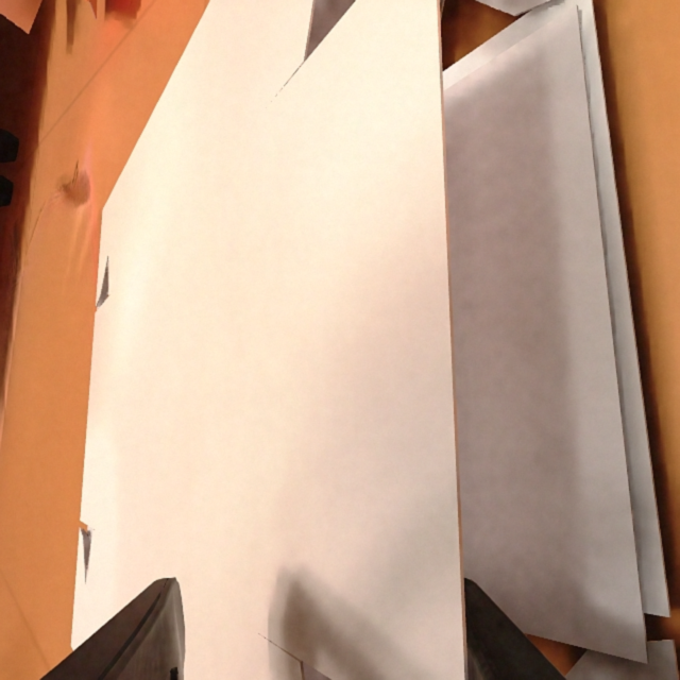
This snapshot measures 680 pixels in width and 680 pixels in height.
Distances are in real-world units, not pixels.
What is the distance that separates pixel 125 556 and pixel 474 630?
171mm

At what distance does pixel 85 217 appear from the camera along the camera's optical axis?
41.9cm

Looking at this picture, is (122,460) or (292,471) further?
(122,460)

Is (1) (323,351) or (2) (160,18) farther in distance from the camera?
(2) (160,18)

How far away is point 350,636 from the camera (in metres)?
0.086

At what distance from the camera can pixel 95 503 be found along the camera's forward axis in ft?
0.900

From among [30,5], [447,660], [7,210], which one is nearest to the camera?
[447,660]

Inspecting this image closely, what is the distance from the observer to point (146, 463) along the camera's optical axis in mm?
199

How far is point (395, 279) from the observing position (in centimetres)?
8.5

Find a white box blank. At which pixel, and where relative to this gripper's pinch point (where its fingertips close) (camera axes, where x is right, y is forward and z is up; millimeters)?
[634, 391], offset (51, 3, 34)

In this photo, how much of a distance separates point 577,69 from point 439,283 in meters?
0.059

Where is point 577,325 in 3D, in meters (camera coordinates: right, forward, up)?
(0.040, 0.101, 0.002)

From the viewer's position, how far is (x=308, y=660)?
0.315ft

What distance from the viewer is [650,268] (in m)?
0.101

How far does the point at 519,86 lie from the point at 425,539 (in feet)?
0.292

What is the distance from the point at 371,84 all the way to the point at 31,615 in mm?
450

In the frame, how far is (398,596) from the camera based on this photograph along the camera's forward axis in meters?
0.078

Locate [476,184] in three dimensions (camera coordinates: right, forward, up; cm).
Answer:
(2.8, 12.2, 3.2)
